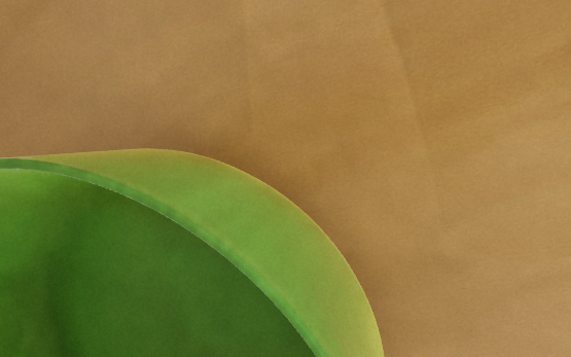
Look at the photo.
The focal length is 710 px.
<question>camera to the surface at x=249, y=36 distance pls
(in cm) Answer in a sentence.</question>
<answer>Relative to the camera, the surface at x=249, y=36 sits at a depth of 17.8 centimetres.</answer>
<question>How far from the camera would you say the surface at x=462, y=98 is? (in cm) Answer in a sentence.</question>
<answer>The distance between the lens and the surface at x=462, y=98 is 16.4 centimetres.</answer>
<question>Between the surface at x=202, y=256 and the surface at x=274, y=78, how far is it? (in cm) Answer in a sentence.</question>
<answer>In the real scene, the surface at x=274, y=78 and the surface at x=202, y=256 are separated by 4.8 centimetres, point to point.</answer>
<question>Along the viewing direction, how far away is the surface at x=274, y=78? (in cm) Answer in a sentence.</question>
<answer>The surface at x=274, y=78 appears at a camera distance of 18.0 centimetres.</answer>
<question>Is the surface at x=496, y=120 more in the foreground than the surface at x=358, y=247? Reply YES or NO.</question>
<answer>YES</answer>
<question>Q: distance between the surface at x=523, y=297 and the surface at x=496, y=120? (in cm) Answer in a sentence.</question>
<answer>The vector from the surface at x=523, y=297 to the surface at x=496, y=120 has a length of 4.7 centimetres.</answer>
